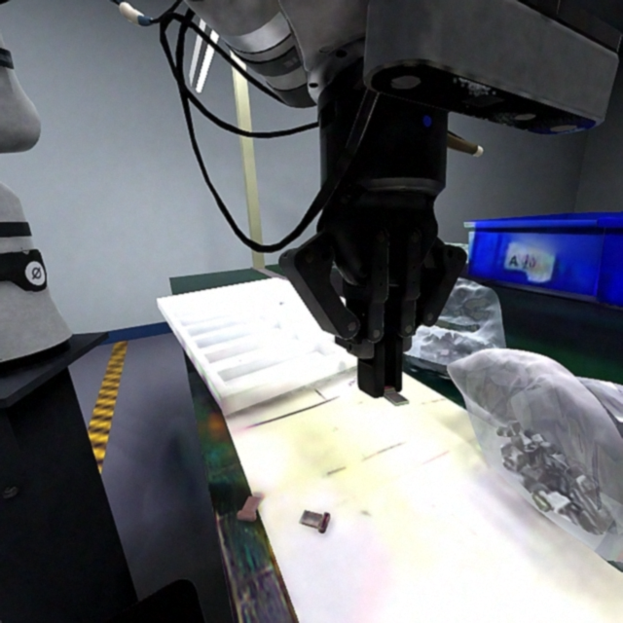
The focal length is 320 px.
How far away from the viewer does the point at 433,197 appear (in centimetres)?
20.4

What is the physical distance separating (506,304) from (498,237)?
0.268 m

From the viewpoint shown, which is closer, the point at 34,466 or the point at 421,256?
the point at 421,256

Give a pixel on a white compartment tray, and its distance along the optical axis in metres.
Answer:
(238,348), 0.482 metres

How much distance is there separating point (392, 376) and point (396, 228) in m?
0.096

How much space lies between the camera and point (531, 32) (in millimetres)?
108

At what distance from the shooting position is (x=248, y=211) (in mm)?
1262

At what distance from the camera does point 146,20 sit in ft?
1.299

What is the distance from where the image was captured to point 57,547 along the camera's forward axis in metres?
0.510

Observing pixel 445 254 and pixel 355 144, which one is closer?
pixel 355 144

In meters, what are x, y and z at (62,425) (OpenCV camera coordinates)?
(-0.423, 0.195, 0.540)

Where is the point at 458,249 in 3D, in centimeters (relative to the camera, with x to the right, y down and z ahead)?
(10.0, -4.2, 21.5)

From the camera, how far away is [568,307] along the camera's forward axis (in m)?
0.647

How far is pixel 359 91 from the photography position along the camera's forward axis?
0.160 meters

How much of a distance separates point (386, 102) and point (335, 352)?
322mm

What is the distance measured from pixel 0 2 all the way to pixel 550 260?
1.085m

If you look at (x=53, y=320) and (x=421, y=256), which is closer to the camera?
(x=421, y=256)

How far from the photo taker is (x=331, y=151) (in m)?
0.176
